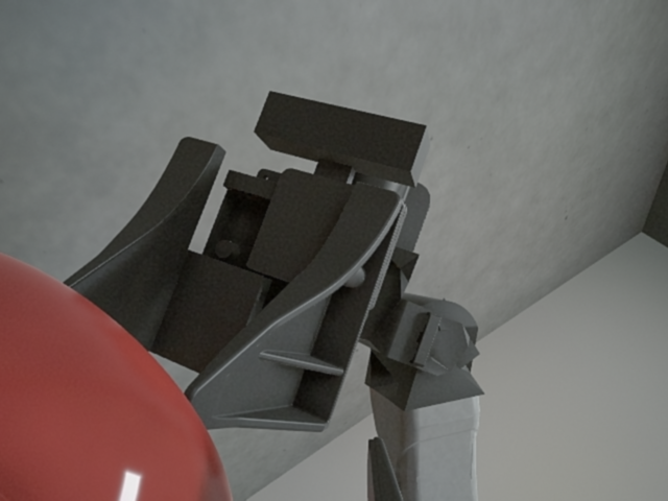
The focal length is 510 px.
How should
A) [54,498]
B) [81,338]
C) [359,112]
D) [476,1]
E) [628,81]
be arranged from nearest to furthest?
[54,498], [81,338], [359,112], [476,1], [628,81]

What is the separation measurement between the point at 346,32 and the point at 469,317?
16.20 inches

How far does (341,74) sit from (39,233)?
38.8 centimetres

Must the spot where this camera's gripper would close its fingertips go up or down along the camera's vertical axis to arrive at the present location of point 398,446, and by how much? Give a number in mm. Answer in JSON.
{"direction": "down", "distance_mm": 79}

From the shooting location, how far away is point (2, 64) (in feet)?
1.422

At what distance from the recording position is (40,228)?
52.9cm

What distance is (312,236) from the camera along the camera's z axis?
0.741ft

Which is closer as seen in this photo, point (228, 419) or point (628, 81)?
point (228, 419)

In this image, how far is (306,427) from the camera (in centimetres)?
18.9

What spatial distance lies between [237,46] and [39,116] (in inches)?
8.10

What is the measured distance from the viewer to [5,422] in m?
0.074

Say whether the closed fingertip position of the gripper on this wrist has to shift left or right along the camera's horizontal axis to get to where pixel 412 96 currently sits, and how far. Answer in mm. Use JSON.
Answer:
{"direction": "right", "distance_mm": 123}

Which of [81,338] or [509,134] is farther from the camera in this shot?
[509,134]

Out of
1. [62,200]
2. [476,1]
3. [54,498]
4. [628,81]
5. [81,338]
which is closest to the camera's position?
[54,498]

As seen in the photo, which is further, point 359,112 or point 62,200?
point 62,200

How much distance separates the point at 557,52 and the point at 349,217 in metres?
0.769

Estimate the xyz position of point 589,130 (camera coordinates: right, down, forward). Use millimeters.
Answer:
(498, -233, 1000)

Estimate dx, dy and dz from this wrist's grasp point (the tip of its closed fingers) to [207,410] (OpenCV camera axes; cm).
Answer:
(-2.3, 0.0, 3.2)

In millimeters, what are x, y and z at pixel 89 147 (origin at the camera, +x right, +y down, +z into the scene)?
(-247, -104, 511)

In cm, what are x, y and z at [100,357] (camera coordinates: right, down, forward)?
(-4.3, 2.0, 9.3)

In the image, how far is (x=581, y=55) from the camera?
85.6 cm

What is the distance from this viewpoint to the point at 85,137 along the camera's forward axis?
19.80 inches

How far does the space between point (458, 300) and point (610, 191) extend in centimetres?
45.7

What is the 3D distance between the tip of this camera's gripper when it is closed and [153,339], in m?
0.138

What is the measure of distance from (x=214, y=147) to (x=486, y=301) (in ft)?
3.419

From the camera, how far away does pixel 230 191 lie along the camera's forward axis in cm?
25.4

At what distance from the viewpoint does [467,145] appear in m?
0.830
